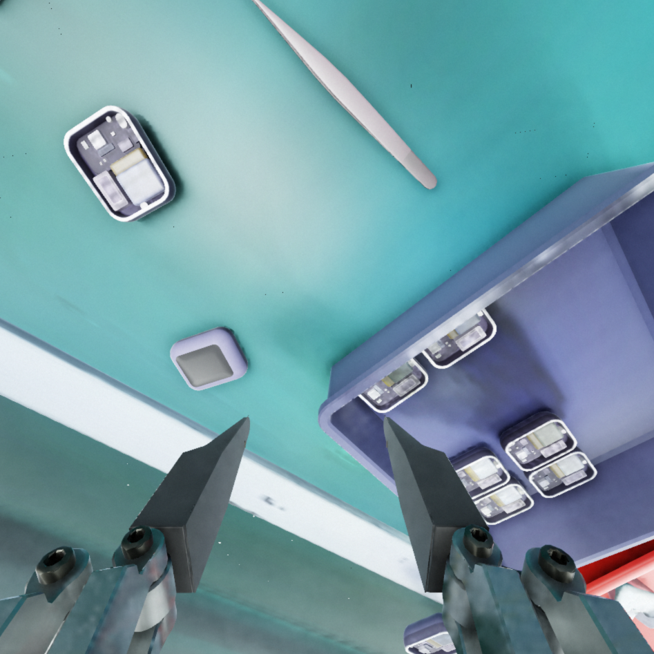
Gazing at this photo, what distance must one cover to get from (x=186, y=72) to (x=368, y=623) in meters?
0.535

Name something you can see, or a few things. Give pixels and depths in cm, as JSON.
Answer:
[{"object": "silver tweezers", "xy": [304, 49], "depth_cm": 13.3}, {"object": "purple watch case", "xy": [210, 349], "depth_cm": 18.3}]

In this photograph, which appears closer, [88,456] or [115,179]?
[115,179]

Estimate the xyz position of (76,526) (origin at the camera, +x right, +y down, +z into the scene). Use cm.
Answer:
(-24.1, 19.2, 27.0)

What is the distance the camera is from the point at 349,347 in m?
0.200

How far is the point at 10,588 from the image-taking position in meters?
0.311

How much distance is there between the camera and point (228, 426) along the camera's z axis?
0.226 meters

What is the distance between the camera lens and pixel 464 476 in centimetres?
22.9

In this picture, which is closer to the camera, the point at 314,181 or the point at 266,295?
the point at 314,181

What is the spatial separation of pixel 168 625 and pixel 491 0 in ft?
0.806

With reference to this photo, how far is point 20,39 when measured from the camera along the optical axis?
13.6cm

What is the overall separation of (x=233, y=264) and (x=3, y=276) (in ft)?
0.474

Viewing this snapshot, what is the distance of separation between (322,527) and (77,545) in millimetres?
250

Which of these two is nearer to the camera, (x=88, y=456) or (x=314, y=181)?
(x=314, y=181)

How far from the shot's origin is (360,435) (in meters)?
0.174

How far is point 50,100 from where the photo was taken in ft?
0.475

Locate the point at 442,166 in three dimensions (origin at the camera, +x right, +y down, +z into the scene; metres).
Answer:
(0.061, -0.085, 0.158)

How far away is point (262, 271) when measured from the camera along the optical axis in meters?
0.179
